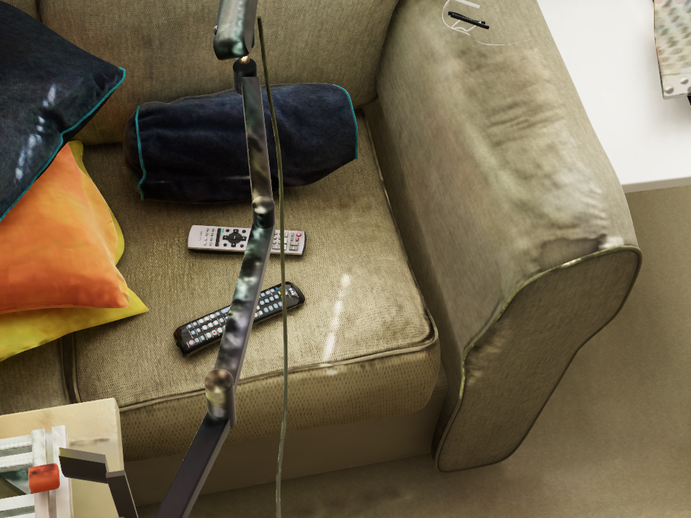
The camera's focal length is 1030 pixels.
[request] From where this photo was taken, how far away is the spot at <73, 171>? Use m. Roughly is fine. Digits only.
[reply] 1.7
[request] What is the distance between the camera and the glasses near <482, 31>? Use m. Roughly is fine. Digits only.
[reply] 1.7
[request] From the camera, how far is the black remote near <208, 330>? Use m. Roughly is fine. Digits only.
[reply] 1.6
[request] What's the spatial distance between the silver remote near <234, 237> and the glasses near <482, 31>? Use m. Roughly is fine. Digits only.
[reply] 0.5
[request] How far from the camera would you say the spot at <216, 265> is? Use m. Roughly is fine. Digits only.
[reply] 1.7
